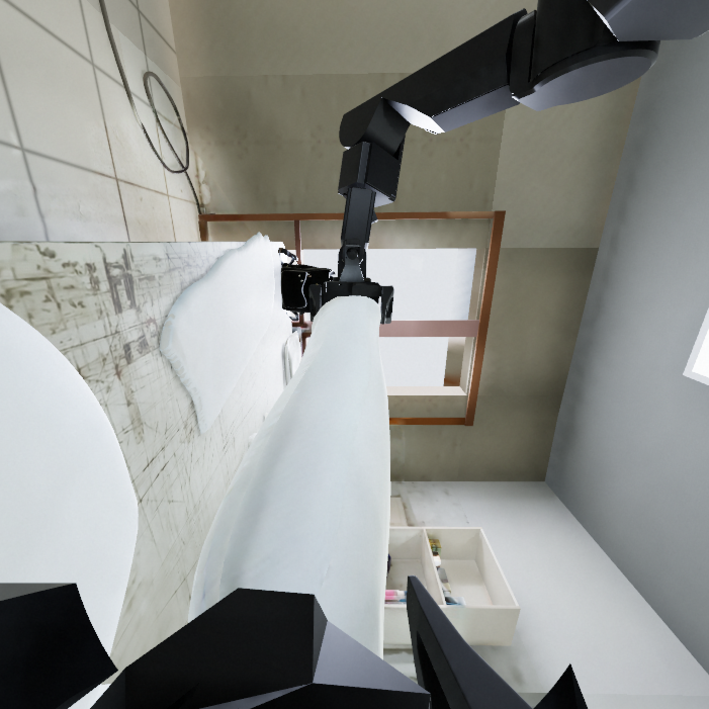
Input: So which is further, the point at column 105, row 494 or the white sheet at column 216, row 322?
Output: white sheet at column 216, row 322
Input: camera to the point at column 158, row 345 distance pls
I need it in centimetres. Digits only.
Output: 49.1
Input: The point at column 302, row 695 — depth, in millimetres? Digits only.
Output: 13
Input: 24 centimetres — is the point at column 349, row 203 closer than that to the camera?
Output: no
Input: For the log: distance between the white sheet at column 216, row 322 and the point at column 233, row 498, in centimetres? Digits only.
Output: 67.0
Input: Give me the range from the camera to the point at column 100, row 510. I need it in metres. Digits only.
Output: 0.246
